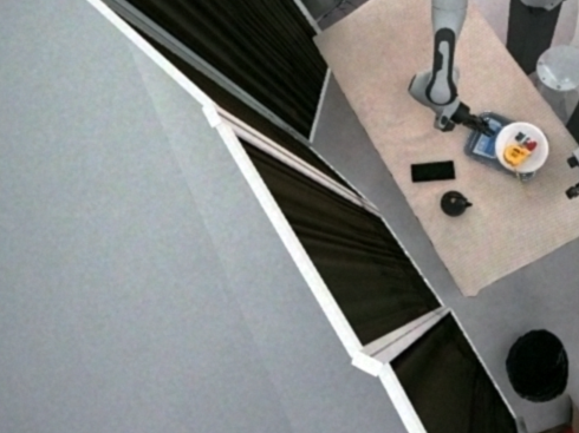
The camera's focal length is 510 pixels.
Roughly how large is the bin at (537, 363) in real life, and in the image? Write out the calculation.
Actual size: about 24.0 cm
Opposite edges: (506, 366), (568, 366)
Size in the image = 568 - 506 = 62 px
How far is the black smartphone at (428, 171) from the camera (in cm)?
189.8
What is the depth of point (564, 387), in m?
2.032
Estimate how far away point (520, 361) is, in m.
2.316
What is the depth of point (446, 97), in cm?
162.6
